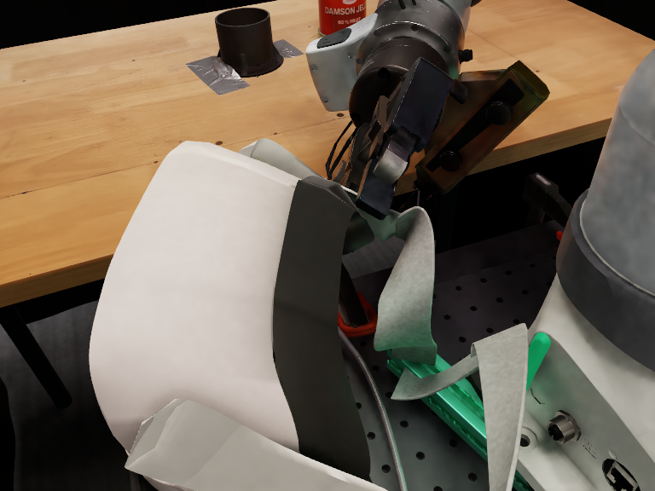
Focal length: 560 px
Give the depth of the white vr headset at pixel <176, 349> relative to the camera.
about 20.6 centimeters

Give the depth of the spot at pixel <612, 244> relative to the camera.
about 26.0 centimeters

Give the depth of the black jar holder at pixel <246, 34> relative to the camera.
about 77.7 centimeters

